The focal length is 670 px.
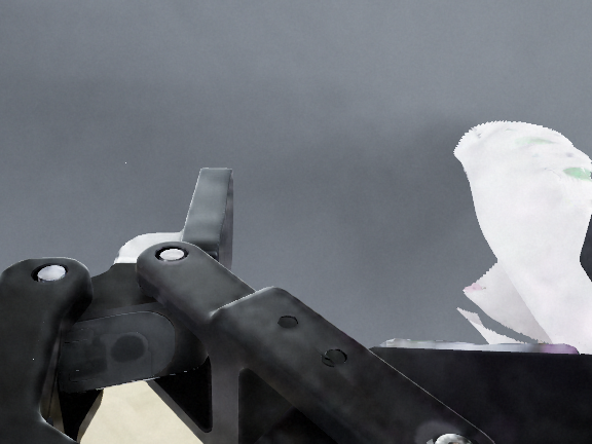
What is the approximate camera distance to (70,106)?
1.492 ft

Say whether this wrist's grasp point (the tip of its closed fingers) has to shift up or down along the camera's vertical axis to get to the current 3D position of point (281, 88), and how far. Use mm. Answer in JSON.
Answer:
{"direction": "up", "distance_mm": 81}

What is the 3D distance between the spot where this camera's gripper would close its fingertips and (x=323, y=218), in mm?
327

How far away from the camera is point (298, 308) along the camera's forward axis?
0.094 meters

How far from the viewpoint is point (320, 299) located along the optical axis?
1.754 feet

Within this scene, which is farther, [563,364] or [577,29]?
[577,29]

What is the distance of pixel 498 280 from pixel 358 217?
0.475 feet

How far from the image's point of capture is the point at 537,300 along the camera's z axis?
0.298m

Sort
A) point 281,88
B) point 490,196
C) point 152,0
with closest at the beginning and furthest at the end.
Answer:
point 490,196 → point 152,0 → point 281,88

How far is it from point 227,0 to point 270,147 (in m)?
0.103

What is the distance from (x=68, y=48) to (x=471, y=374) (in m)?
0.405

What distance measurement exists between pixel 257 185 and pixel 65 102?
0.468 ft

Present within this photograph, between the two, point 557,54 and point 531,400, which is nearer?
point 531,400

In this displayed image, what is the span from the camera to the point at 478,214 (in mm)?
350

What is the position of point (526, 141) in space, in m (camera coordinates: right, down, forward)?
(0.125, -0.044, 0.366)

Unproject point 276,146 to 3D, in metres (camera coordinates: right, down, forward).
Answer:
(-0.013, -0.053, 0.470)

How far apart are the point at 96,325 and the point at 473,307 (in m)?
0.468

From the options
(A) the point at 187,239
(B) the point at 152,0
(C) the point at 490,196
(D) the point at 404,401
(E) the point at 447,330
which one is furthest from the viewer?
(E) the point at 447,330

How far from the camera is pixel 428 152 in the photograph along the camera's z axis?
1.554 ft

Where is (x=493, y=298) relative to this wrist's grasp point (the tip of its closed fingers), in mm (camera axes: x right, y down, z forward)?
(82, 51, 199)

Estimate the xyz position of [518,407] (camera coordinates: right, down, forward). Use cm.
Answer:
(2.9, 2.4, 8.9)

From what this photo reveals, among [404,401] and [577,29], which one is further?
[577,29]

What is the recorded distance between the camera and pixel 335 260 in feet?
1.695

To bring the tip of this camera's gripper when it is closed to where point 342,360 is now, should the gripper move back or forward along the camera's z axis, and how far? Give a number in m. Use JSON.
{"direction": "back", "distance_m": 0.088}

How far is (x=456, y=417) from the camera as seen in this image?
0.077 metres

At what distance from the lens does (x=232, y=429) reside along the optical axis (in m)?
0.100

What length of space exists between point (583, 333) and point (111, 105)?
0.326 meters
